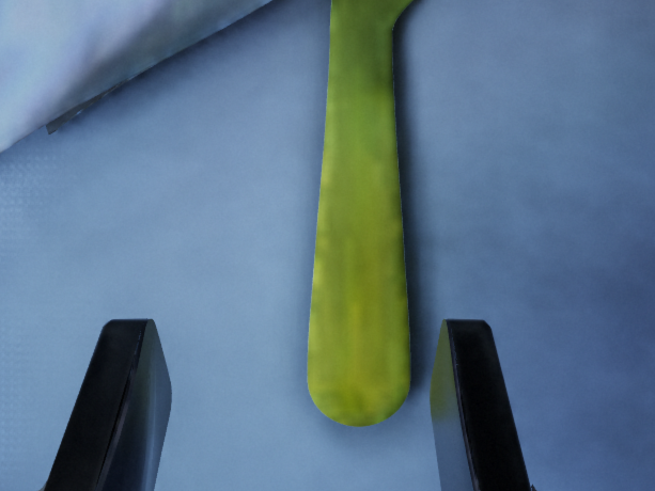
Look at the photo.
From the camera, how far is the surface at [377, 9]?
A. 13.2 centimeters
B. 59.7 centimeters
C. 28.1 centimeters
A
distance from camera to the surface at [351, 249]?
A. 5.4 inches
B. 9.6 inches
A
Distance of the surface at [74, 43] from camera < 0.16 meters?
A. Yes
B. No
A
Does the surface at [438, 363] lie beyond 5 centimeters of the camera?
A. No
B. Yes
B
